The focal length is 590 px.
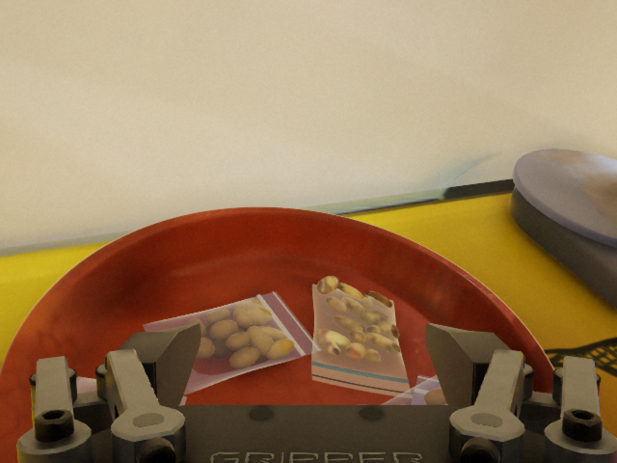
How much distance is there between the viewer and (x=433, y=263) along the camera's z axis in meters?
0.352

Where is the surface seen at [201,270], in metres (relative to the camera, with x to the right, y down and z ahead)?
(-0.064, 0.023, 0.353)

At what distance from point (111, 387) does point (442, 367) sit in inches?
3.75

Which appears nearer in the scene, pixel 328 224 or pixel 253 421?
pixel 253 421

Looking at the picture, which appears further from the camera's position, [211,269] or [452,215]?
[452,215]

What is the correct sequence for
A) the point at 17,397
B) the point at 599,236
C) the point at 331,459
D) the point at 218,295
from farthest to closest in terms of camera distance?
the point at 599,236, the point at 218,295, the point at 17,397, the point at 331,459

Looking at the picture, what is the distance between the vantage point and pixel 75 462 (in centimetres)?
8.4

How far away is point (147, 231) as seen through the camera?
333 mm

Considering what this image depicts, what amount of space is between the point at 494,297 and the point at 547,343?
0.052 metres

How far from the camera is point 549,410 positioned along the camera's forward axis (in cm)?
12.8

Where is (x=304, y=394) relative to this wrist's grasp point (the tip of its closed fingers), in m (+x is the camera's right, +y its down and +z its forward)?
(-0.003, 0.047, 0.084)

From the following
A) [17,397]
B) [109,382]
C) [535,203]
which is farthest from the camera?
[535,203]

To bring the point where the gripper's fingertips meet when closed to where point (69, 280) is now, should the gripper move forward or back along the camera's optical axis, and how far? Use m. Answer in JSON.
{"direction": "forward", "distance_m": 0.088}

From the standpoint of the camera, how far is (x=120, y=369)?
112mm

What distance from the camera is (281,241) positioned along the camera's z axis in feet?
1.219

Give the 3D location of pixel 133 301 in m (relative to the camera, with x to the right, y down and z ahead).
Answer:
(-0.095, 0.038, 0.323)

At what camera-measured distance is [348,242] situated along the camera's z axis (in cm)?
37.1

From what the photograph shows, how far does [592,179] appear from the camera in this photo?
1.567 feet

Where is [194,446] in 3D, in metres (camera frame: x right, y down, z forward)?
(-0.018, 0.035, 0.096)

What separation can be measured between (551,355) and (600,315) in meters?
0.062

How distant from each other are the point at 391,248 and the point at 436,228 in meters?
0.088

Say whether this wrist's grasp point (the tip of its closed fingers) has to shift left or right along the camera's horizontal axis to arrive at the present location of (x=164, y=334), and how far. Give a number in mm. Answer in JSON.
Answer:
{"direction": "left", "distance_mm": 41}

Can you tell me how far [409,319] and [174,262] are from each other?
0.141 meters

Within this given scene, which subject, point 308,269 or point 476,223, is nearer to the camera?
point 308,269

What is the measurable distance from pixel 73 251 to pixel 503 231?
304 millimetres

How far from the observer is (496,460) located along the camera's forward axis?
0.273 feet

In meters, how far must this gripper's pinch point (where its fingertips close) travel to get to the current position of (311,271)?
0.166
